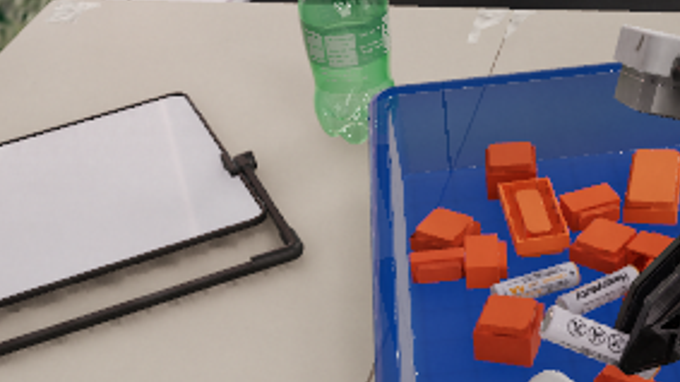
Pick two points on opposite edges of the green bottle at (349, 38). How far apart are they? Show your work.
True span ≈ 5.7 cm
Edge pixels: (305, 46), (391, 31)
Span in the image = √((391 - 305)² + (46 - 31)²) = 87 px
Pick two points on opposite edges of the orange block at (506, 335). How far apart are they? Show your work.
True span ≈ 3.7 cm
Edge pixels: (503, 362), (513, 295)
Span in the image = √((513 - 503)² + (362 - 295)²) = 68 px
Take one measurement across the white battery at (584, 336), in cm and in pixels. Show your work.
True span ≈ 3.3 cm
Edge pixels: (543, 319), (621, 351)
Span in the image = √((621 - 543)² + (351 - 319)²) = 84 px
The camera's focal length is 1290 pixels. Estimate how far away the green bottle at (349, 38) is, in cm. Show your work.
Distance = focal length · true span / span in the image = 1290 · 5.7 / 87 = 84.5 cm
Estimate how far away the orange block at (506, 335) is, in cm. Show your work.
Distance = focal length · true span / span in the image = 1290 · 3.7 / 68 = 70.2 cm
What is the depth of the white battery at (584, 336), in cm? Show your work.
Distance = focal length · true span / span in the image = 1290 · 3.3 / 84 = 50.7 cm
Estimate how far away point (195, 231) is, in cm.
80.7
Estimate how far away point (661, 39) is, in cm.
45.6
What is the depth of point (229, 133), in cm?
91.7
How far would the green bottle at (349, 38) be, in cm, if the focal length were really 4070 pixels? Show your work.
Distance = focal length · true span / span in the image = 4070 · 5.7 / 87 = 266.7 cm
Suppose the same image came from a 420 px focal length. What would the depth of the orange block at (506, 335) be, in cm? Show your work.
Distance = focal length · true span / span in the image = 420 · 3.7 / 68 = 22.9 cm
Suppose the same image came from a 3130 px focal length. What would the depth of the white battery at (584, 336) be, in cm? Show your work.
Distance = focal length · true span / span in the image = 3130 · 3.3 / 84 = 123.0 cm
